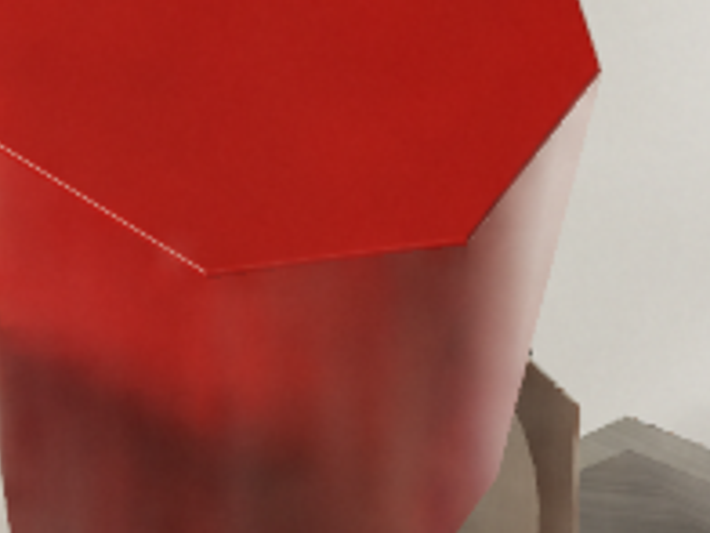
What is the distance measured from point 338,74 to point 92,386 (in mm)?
16

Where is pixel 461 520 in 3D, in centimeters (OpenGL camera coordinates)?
(0.5, -1.1, -12.4)

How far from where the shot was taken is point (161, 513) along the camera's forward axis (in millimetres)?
110

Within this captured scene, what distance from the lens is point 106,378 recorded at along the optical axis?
0.342ft

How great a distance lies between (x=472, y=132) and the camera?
0.098 m

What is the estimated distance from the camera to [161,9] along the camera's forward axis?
99mm

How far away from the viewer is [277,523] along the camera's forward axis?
0.364 feet

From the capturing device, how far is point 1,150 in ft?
0.315

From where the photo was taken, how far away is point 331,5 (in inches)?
3.94

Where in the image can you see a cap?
(182, 45)

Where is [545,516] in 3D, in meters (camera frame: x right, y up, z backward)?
(0.009, -0.012, -0.133)

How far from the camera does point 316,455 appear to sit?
0.107 meters
